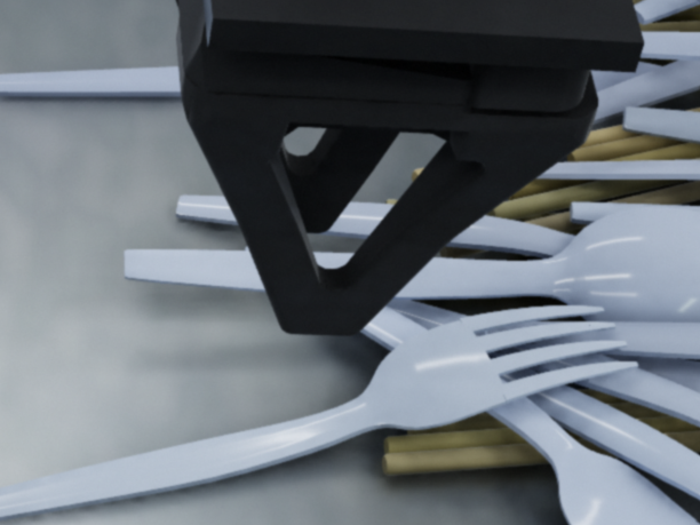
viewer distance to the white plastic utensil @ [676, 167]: 62.6 centimetres.
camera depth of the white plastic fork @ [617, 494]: 56.3 centimetres.
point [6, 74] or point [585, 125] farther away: Point [6, 74].
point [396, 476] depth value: 56.6 centimetres.
